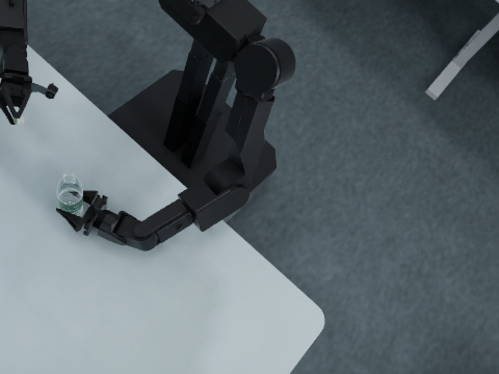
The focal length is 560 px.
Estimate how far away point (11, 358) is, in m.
1.341
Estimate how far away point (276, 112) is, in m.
2.726
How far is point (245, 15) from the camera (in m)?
1.343
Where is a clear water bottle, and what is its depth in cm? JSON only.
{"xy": [70, 203], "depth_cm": 139.8}
